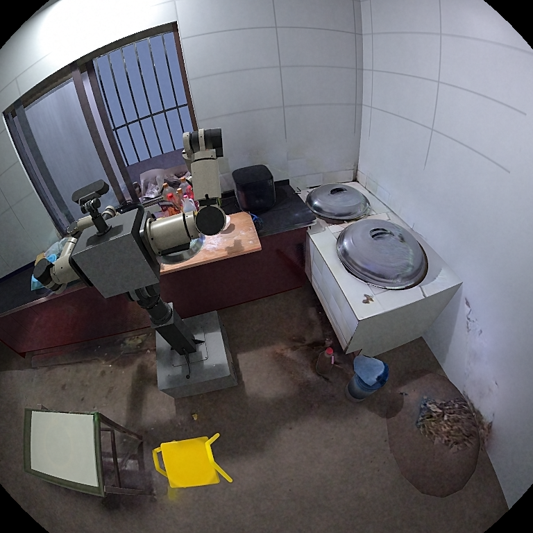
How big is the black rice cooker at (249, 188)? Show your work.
Real size ≈ 27.1 cm
Endpoints: (234, 192), (274, 184)
Size in the image = √((274 - 234)² + (192 - 184)²) = 41 px
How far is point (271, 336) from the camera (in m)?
1.791
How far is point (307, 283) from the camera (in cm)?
212.1
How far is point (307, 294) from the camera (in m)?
2.037
